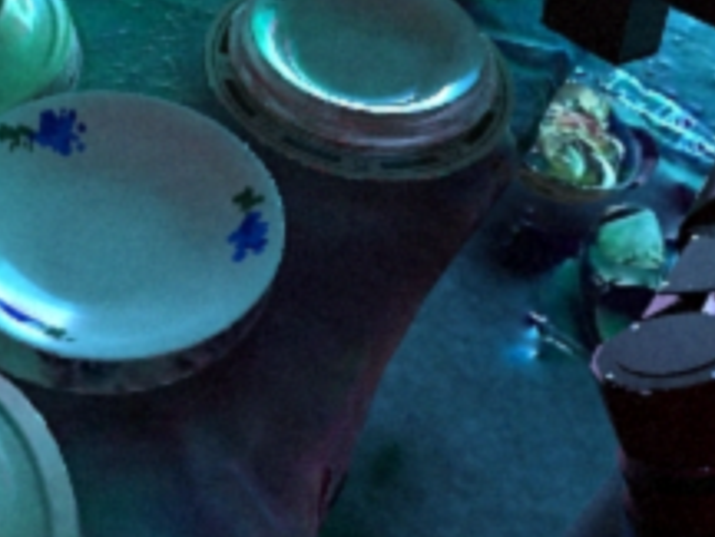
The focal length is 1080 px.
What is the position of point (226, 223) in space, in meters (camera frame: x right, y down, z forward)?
(-0.090, -0.030, 0.748)

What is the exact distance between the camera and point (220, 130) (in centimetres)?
77.9

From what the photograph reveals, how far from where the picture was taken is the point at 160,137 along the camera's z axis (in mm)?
780

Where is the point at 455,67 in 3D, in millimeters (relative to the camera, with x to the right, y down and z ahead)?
(74, -158, 874)

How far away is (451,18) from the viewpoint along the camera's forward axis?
90.5cm

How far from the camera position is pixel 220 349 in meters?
0.702

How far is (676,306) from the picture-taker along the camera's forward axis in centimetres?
53.3

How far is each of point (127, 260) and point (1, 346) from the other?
10.5 cm

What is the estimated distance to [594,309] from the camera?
172.7 cm

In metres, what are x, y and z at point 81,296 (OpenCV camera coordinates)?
(-0.179, 0.020, 0.697)

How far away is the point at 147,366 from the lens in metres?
0.683

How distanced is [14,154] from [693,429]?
47.6 cm

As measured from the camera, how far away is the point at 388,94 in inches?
34.46

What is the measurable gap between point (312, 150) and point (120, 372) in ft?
0.795

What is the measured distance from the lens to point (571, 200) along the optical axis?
73.52 inches
